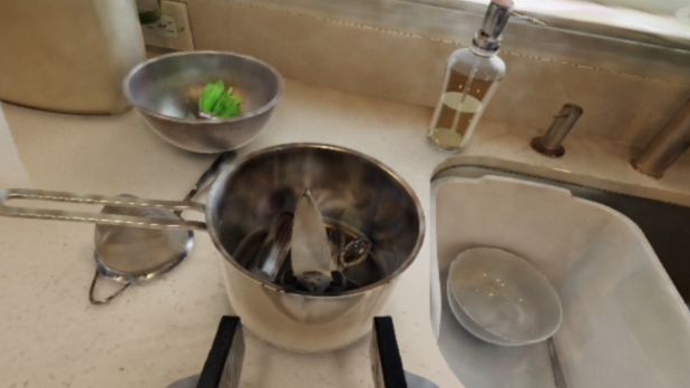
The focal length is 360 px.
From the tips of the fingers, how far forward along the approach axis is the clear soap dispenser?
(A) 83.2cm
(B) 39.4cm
(B)
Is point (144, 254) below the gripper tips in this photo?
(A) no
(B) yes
(A)
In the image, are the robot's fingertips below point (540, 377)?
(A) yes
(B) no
(B)
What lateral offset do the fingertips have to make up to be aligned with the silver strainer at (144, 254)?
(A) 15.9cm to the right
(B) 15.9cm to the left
(B)
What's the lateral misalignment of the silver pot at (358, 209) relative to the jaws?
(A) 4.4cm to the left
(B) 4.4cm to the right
(B)
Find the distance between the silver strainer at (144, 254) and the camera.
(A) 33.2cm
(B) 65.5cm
(A)
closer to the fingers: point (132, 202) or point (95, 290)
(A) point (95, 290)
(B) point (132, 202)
(B)
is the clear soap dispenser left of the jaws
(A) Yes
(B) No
(B)
